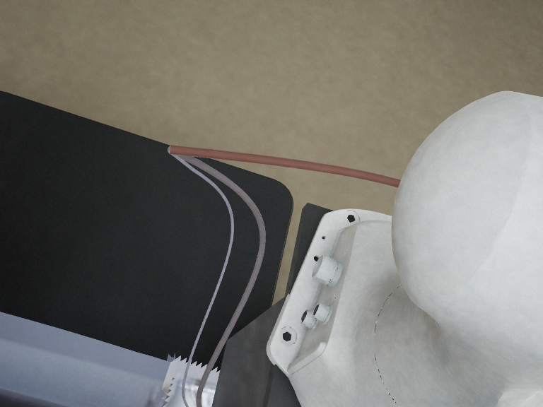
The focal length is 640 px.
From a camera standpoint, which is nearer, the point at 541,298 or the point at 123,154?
the point at 541,298

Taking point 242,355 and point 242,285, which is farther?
point 242,285

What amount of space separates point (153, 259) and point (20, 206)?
0.800 feet

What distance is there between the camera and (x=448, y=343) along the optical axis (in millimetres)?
308

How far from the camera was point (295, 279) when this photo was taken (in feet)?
1.902

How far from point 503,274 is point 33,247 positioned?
0.993 metres

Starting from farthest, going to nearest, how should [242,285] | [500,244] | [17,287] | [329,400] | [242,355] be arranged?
[242,285] → [17,287] → [242,355] → [329,400] → [500,244]

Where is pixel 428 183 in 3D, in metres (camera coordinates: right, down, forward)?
(0.059, -0.008, 0.240)

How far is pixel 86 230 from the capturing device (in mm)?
1119

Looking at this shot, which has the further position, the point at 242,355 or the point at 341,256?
the point at 242,355

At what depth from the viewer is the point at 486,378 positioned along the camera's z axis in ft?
0.954

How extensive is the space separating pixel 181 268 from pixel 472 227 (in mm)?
955

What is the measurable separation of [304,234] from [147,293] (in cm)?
58.2

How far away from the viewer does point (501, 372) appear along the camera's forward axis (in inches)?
10.65

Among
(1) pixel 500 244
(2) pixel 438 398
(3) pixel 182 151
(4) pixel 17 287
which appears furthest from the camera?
(4) pixel 17 287

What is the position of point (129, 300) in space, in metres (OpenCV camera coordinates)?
(-0.244, 0.167, 1.097)

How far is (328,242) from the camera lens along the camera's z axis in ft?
1.961

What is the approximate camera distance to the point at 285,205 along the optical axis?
4.073 ft

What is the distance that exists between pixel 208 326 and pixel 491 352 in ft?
2.946

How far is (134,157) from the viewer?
1.191 m

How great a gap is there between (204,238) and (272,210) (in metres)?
0.147

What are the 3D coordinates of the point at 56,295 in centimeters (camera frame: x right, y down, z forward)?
(-36.0, 15.4, 106.7)

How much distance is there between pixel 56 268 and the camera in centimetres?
108.2
